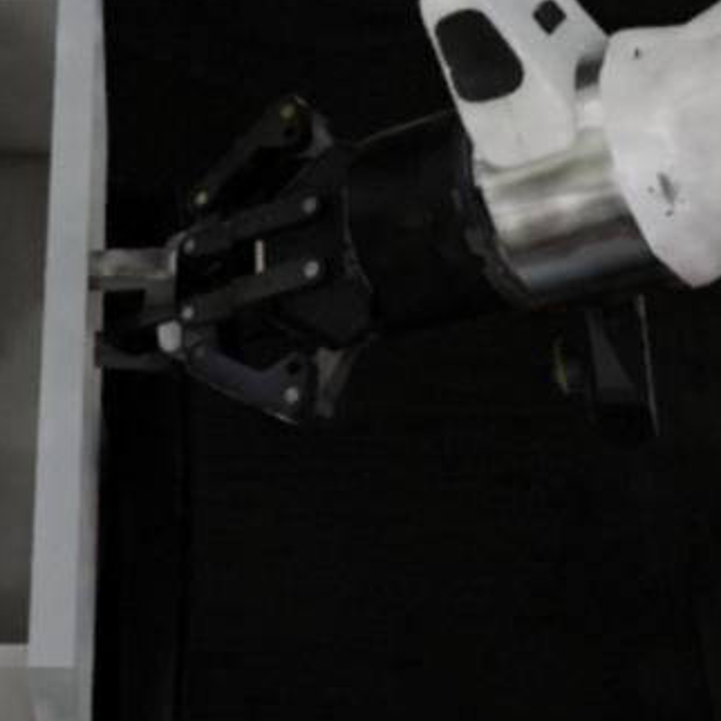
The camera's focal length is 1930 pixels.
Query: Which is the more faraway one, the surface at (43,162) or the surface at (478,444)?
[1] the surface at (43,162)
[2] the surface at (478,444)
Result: 2
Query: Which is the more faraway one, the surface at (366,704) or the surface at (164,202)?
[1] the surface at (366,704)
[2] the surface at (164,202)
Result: 1
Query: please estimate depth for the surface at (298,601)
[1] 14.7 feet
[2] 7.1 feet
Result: 2
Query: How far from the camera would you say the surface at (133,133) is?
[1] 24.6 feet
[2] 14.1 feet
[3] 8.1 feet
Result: 3
